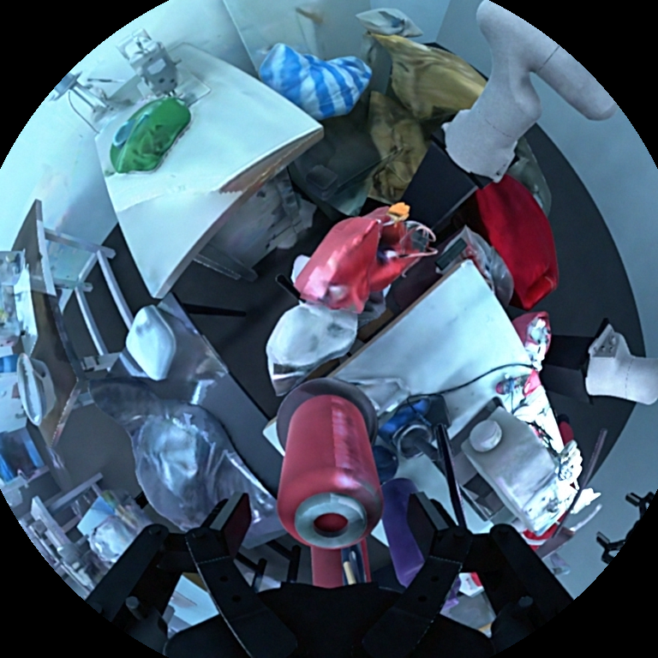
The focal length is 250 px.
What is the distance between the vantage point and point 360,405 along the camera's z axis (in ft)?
0.882

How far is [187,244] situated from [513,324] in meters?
0.862

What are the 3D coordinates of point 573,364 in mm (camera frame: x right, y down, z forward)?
(697, 101, 472)

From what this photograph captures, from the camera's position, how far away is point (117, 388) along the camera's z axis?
52.8cm

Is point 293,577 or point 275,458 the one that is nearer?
point 275,458

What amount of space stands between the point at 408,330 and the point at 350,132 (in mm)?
921

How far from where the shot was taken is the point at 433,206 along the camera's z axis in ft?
2.035

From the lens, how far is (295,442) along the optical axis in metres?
0.159

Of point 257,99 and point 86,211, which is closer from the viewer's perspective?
point 257,99

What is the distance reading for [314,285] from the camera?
230 mm

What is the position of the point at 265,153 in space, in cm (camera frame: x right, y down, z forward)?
(-14.3, -39.3, 45.9)

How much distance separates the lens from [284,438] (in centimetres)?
26.4

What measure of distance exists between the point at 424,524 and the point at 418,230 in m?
0.474

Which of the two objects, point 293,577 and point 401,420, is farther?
point 293,577

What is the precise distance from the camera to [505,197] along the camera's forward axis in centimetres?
68.8

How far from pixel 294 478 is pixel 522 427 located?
16.94 inches

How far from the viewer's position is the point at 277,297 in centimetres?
117.6
